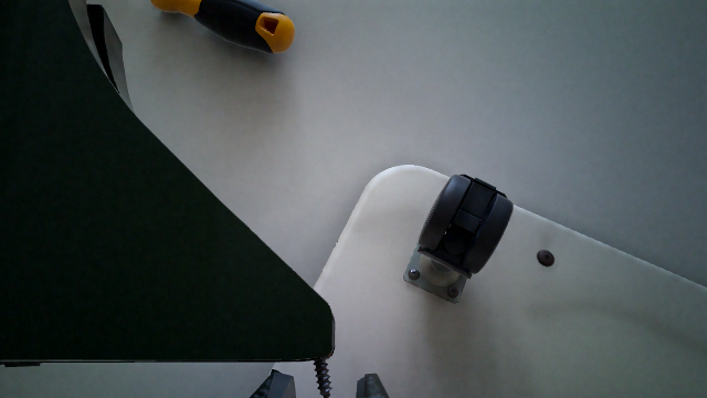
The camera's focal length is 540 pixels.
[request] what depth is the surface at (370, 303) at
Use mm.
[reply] 290
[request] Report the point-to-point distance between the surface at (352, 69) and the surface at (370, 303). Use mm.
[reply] 176
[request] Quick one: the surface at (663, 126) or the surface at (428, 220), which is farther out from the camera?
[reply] surface at (663, 126)
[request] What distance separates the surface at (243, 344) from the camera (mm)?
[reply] 119
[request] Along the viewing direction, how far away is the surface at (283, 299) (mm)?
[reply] 125
